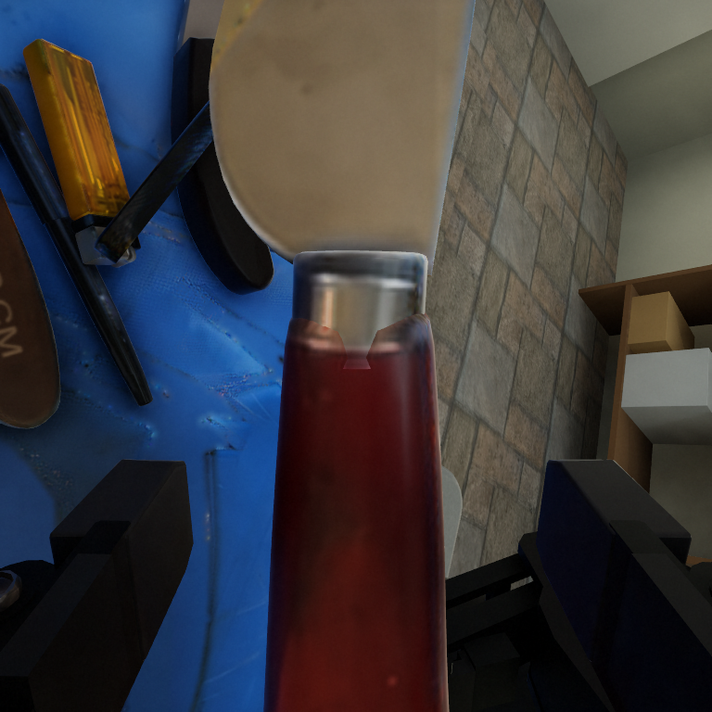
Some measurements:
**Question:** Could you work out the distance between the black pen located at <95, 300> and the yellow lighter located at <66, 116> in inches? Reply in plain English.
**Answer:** Somewhere around 2.6 inches.

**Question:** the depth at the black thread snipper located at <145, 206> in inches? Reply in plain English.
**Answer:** 7.1 inches, roughly.

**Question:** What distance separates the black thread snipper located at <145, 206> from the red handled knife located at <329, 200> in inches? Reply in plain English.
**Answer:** Close to 5.4 inches.

